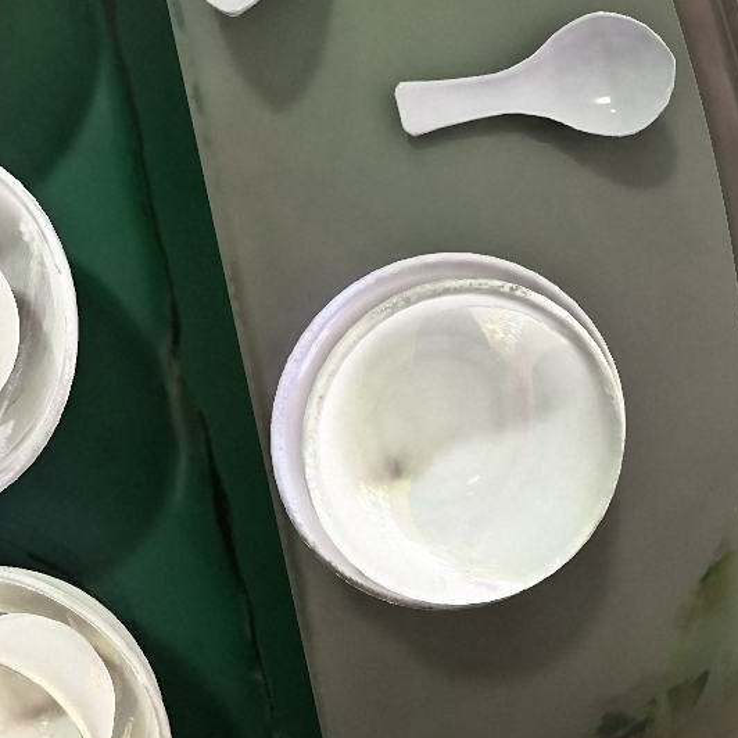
What's the z-distance of the cup at (36, 697) from the camera? I need it in millimeters.
It's roughly 236 mm from the lens.
Depth of pixel (411, 484) from the viewer? I need it in millimeters.
Around 195 mm.
Estimate how far from the lens pixel (136, 272) is. I need it in millimeters.
It's about 238 mm away.
What is the depth value of pixel (400, 379)? I need it in millimeters.
Looks like 194 mm.
Compute the depth of pixel (92, 669) in camera coordinates. I need it in millimeters.
Approximately 212 mm.
Estimate the camera's range to pixel (113, 479). I need it in millimeters.
It's roughly 244 mm from the lens.
What's the camera's distance to pixel (95, 461)? I need it in millimeters.
Somewhere near 243 mm.
